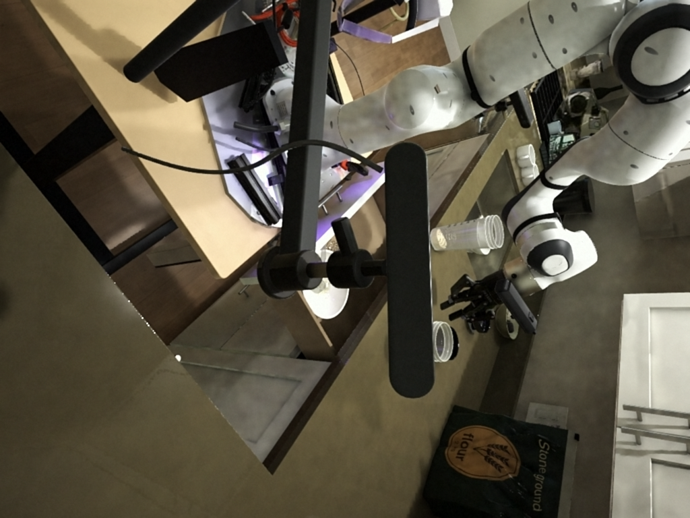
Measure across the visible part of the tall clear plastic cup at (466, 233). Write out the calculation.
Actual size: about 7.8 cm
Edge pixels: (464, 222), (469, 249)
Size in pixels = sqrt((469 - 464)^2 + (249 - 222)^2) = 27 px
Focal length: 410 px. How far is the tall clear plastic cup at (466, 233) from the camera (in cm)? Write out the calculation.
Distance from the camera = focal length * actual size / size in pixels = 410 * 7.8 / 27 = 118.4 cm
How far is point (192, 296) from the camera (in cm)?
159.2
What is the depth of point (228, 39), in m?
0.621
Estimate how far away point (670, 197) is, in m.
1.612
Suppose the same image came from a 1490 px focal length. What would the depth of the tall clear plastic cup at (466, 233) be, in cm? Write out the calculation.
Distance from the camera = focal length * actual size / size in pixels = 1490 * 7.8 / 27 = 430.4 cm
